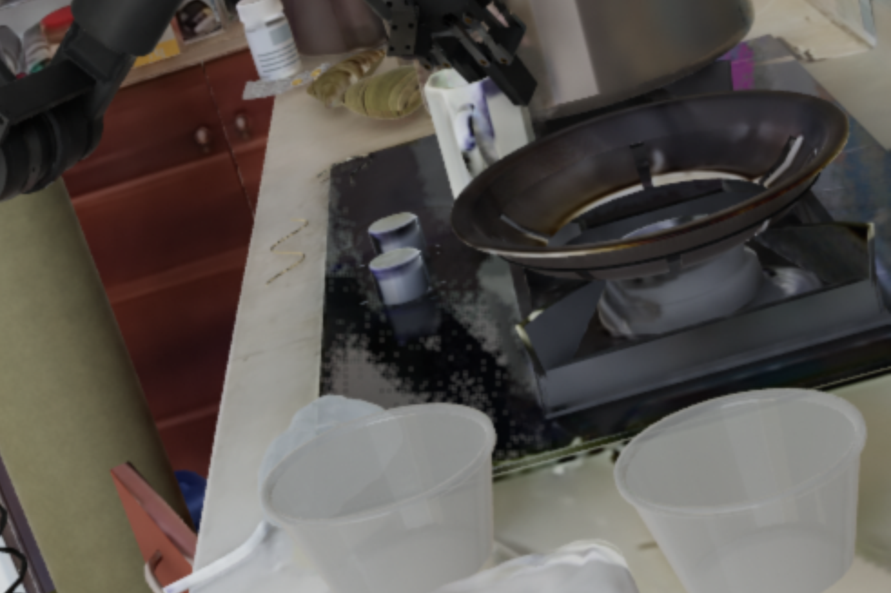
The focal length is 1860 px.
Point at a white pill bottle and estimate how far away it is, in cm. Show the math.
Location: (271, 66)
Edge pixels: (252, 55), (293, 42)
Apparent span = √((293 - 252)² + (55 - 42)²) = 43 px
Actual span ≈ 5.4 cm
Depth = focal length × actual span / apparent span = 1860 × 5.4 / 43 = 233.6 cm
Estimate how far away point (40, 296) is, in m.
1.765
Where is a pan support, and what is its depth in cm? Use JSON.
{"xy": [568, 367], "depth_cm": 113.8}
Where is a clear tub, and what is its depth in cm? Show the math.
Location: (398, 501)
Edge pixels: (297, 546), (491, 463)
Apparent span = √((491 - 297)² + (546 - 463)²) = 211 px
Actual span ≈ 11.2 cm
Depth = focal length × actual span / apparent span = 1860 × 11.2 / 211 = 98.7 cm
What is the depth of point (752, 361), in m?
1.124
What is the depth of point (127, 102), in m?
2.698
